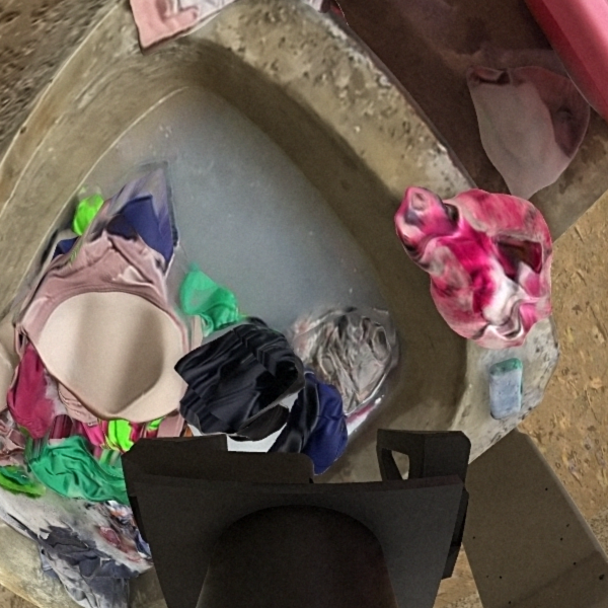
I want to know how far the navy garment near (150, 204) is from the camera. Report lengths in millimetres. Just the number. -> 315
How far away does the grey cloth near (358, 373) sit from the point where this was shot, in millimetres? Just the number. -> 374
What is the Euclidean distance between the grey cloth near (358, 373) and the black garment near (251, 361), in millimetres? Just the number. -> 112
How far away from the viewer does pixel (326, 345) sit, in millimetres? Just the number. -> 372
